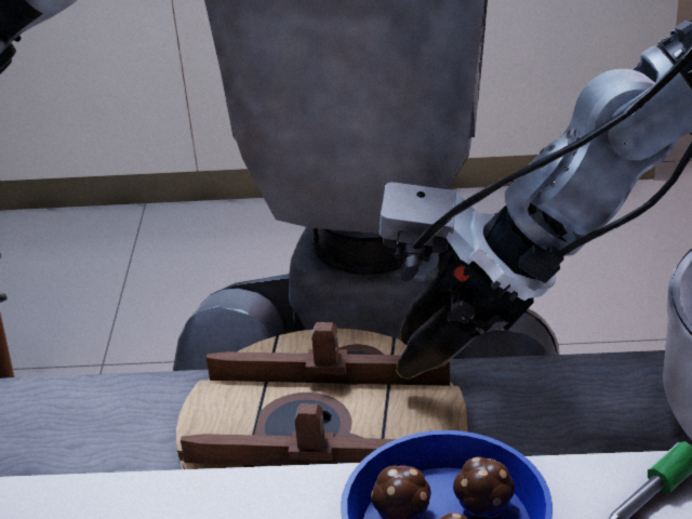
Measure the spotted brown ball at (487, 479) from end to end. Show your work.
Real span ≈ 2.9 cm
Edges: (468, 511), (499, 462)
Span in the image = √((499 - 468)² + (511 - 462)²) = 58 px
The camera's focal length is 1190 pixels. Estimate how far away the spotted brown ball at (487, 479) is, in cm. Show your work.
Distance from the camera = focal length × real span / span in the image = 1190 × 2.9 / 58 = 59.5 cm
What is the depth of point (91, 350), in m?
2.109
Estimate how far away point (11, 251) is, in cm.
239.0
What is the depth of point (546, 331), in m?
0.986
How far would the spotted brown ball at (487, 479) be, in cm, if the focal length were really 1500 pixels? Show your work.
Distance from the camera = focal length × real span / span in the image = 1500 × 2.9 / 58 = 75.0 cm
